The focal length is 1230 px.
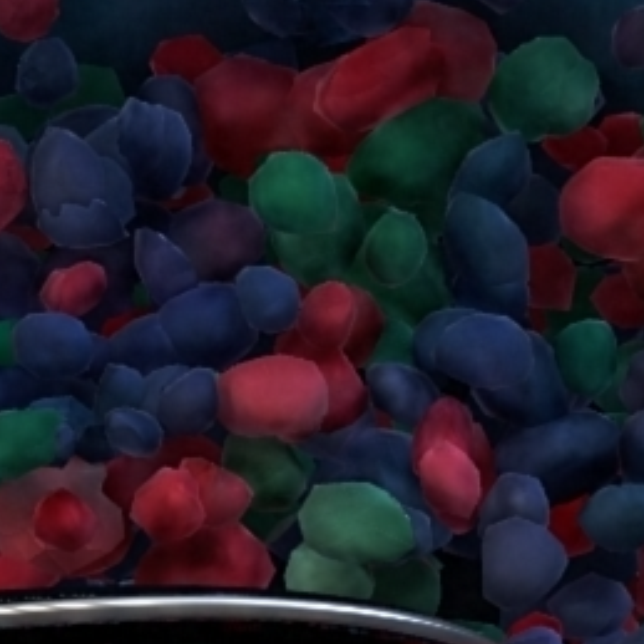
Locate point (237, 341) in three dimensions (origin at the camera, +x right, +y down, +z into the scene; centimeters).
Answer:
(-0.5, 0.1, 7.2)

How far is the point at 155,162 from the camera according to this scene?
0.072m

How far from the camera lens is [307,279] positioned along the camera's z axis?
7.4cm

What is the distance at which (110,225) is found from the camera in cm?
7.2

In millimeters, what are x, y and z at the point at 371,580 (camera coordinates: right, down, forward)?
(3, 15, 69)

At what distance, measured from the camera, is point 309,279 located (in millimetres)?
74

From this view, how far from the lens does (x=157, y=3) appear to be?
0.265 feet

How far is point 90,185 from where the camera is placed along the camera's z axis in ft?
0.231

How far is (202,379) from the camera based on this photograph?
0.221 ft

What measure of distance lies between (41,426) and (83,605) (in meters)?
0.020

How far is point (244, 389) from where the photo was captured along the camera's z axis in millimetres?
68

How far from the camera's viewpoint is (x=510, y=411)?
2.86 inches

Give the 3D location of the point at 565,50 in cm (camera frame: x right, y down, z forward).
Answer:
(1.4, -1.6, 7.1)
